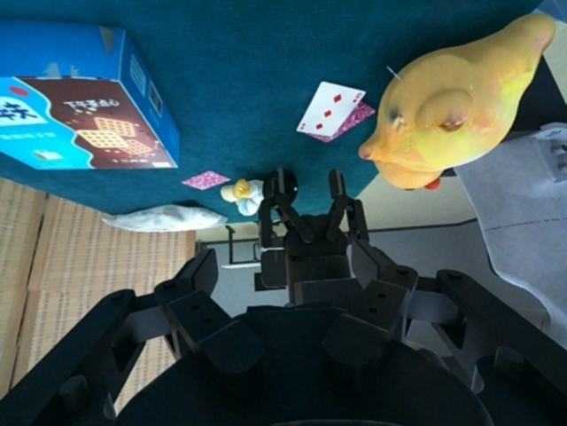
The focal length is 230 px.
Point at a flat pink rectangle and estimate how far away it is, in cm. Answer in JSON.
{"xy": [205, 184], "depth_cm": 49.4}
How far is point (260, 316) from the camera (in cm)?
7.8
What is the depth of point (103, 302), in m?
0.089
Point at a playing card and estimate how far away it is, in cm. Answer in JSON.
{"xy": [320, 122], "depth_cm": 31.3}
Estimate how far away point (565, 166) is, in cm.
35.1
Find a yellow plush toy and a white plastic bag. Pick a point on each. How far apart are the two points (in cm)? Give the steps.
Yellow plush toy: at (427, 110), depth ≈ 17.5 cm
White plastic bag: at (175, 216), depth ≈ 59.7 cm
Offset in the image plane ≈ 39.9 cm
Depth offset = 59.7 - 17.5 = 42.2 cm
Distance = √(offset in the image plane² + depth offset²) = √(39.9² + 42.2²) = 58.1 cm
